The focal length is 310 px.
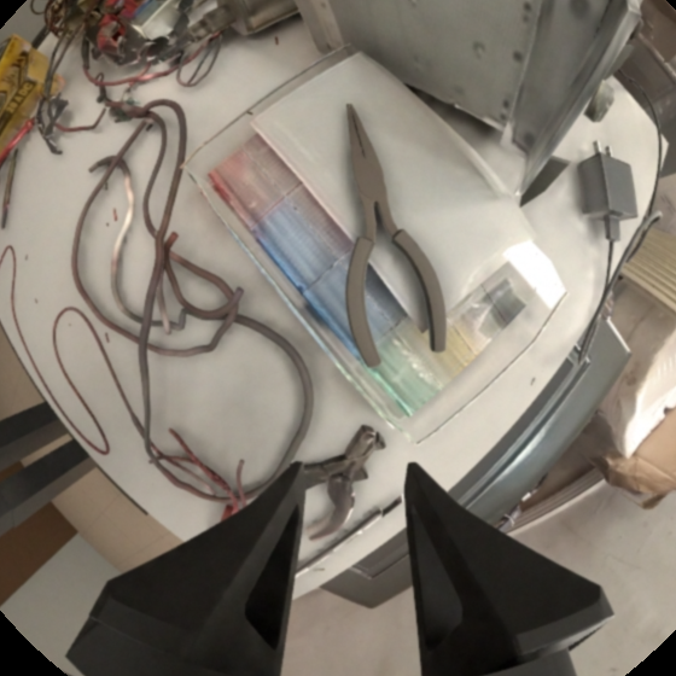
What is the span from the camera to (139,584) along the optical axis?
3.1 cm

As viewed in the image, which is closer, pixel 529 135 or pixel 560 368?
pixel 529 135

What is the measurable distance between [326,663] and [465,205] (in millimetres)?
1227

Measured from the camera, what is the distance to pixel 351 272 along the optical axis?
13.8 centimetres

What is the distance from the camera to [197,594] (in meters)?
0.033

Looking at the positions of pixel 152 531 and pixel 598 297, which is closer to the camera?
pixel 598 297

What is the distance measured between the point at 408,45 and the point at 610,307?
230mm

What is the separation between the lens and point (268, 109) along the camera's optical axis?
0.136 m

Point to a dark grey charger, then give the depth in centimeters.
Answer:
(601,202), 13.9 centimeters

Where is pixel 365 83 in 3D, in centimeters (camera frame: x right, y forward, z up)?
(1.4, 13.0, 13.9)

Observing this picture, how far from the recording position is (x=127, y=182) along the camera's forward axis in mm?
177

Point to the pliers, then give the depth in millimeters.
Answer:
(354, 299), 140 millimeters

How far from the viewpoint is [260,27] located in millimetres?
141

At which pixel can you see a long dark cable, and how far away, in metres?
(145, 374), 0.169 metres

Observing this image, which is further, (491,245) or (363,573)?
(363,573)

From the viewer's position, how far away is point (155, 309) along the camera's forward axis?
19.8 centimetres

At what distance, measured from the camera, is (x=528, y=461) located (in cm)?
21.5

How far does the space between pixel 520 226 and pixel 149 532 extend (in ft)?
6.499

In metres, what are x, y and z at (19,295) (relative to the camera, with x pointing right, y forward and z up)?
(-0.349, 0.211, 0.039)

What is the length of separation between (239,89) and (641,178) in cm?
33.8
